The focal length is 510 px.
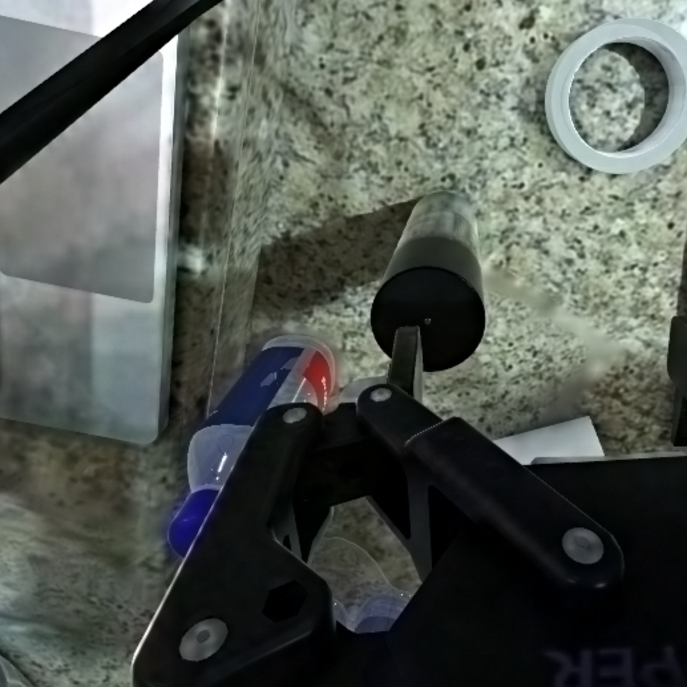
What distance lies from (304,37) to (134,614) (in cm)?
42.0

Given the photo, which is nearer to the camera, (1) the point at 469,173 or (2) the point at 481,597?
(2) the point at 481,597

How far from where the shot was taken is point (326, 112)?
1.162 ft

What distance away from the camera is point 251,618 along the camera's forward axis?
0.08 meters

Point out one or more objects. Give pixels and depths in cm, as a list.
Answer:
- cylindrical container (432, 221): 28.1 cm

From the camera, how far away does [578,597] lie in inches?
2.69

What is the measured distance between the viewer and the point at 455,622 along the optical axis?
0.07m

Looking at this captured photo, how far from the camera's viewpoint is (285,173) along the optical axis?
0.38m

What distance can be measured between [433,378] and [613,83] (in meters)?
0.27

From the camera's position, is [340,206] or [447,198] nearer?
[447,198]

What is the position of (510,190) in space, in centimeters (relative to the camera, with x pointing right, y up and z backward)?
(12.7, 11.6, -34.8)

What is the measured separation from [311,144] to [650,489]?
34.0 cm

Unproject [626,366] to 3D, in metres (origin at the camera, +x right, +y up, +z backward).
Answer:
(0.237, -0.017, -0.392)

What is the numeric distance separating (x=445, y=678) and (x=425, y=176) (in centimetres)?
33.8

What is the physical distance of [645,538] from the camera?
0.256 ft

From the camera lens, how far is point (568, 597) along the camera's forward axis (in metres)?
0.07

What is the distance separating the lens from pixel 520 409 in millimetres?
434

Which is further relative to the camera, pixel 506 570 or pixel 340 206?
pixel 340 206
